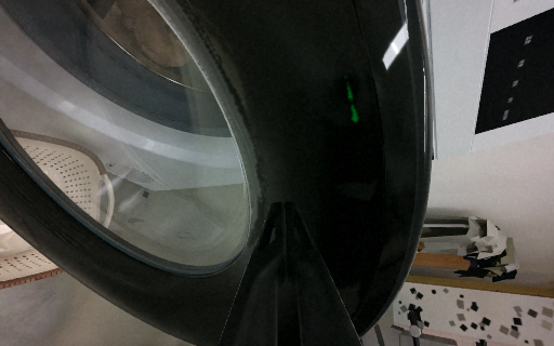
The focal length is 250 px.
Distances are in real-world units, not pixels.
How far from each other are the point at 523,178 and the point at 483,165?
29.2 cm

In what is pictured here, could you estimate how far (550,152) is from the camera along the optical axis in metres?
1.179

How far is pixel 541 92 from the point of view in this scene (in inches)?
10.22

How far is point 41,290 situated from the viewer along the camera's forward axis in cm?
52.5

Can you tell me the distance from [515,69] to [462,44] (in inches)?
2.75

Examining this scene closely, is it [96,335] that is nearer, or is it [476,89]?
[476,89]

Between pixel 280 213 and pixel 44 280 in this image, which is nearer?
pixel 280 213

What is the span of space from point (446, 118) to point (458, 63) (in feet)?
0.266

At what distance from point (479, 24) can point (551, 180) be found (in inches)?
71.21

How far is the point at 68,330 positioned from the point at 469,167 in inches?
69.62

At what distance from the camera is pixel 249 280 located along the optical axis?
6.4cm

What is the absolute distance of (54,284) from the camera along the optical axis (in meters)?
0.544

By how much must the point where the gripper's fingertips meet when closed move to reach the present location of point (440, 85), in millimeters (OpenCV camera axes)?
(161, -99, 156)

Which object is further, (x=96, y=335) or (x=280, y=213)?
(x=96, y=335)

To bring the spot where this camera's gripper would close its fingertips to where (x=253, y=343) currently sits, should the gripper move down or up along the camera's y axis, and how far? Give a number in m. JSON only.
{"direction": "down", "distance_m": 0.023}

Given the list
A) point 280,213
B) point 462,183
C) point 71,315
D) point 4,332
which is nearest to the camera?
point 280,213

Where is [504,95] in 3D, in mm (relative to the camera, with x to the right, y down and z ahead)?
(236, -80, 262)

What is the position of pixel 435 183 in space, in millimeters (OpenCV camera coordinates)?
(1016, 66, 1620)

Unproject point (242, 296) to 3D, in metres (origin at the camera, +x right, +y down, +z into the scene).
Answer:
(-0.008, 0.030, 0.060)

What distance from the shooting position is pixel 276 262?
71mm

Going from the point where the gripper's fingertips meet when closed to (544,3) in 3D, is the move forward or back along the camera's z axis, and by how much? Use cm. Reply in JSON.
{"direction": "forward", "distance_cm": 8.8}

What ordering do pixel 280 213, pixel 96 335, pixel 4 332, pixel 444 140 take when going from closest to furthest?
pixel 280 213, pixel 444 140, pixel 4 332, pixel 96 335

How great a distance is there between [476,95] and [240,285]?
12.23 inches

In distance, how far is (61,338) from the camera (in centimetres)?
54.4

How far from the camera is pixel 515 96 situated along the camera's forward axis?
26.4 cm

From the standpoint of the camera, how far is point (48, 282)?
535 millimetres

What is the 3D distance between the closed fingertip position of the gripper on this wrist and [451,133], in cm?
31.5
